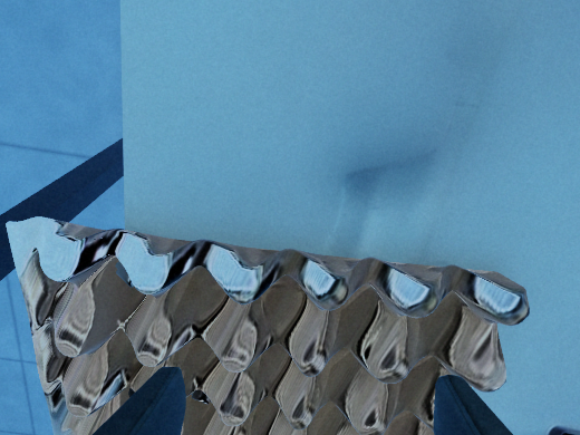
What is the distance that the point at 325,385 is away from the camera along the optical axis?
0.939 ft

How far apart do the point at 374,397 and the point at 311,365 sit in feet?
0.208

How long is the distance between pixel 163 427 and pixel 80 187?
0.592 m

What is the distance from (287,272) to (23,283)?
0.527 feet

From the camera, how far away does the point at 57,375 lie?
274 millimetres

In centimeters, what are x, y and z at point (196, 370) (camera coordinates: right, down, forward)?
(-6.7, 11.0, 28.3)

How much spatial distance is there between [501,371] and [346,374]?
0.336 feet

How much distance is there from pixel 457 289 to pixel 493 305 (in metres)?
0.021

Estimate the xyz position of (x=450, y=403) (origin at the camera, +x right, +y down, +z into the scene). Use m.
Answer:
(0.035, 0.040, 0.086)

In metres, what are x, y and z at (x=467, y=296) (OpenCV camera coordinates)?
(0.107, 0.047, 0.237)

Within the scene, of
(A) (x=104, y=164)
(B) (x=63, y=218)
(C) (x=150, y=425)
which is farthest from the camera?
(A) (x=104, y=164)

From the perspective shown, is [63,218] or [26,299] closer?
[26,299]

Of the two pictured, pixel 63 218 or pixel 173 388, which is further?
pixel 63 218

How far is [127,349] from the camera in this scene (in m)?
0.287

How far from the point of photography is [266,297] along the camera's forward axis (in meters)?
0.270

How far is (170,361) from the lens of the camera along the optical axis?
270mm

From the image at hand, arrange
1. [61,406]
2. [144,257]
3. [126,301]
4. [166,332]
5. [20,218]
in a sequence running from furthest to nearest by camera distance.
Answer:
[20,218] > [61,406] > [126,301] > [166,332] > [144,257]

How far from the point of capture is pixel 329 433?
0.308 meters

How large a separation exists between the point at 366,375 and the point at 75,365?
202 mm

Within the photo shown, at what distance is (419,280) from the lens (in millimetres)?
231

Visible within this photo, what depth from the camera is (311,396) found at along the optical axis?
0.892 feet

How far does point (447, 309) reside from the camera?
10.76 inches
